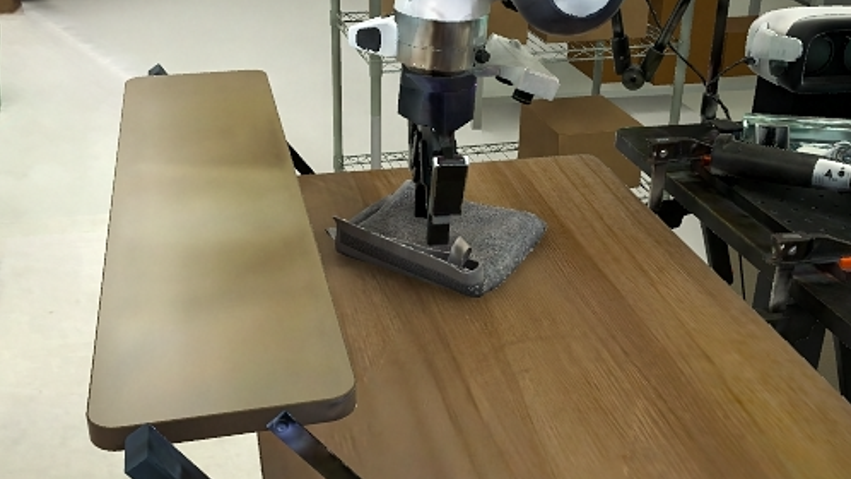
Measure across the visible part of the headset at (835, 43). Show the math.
True size ≈ 10.6 cm
Opposite edges: (835, 6), (835, 91)
Size in pixels = 91 - 6 = 85 px
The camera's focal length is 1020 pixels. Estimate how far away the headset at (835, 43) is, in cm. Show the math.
Distance from the camera = focal length × true size / size in pixels = 1020 × 10.6 / 85 = 127.2 cm
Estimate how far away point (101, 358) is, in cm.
60.1
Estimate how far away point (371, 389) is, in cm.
79.8
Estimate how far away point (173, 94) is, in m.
1.04
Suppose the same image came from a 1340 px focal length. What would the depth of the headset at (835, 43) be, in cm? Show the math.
Distance from the camera = focal length × true size / size in pixels = 1340 × 10.6 / 85 = 167.1 cm
